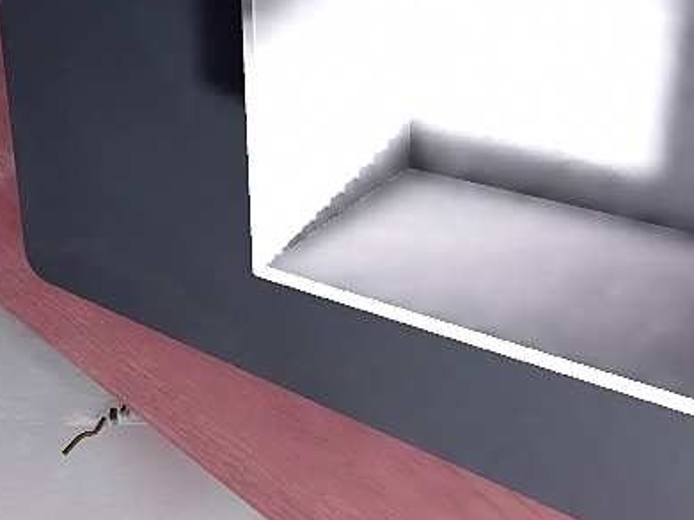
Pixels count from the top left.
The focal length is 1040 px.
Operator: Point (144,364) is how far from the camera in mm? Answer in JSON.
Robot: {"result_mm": 356}
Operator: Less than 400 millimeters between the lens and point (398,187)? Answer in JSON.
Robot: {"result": true}
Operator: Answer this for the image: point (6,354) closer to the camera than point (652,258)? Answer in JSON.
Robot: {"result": false}
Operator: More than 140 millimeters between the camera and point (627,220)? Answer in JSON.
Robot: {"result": true}
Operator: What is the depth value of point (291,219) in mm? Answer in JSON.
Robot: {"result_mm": 220}
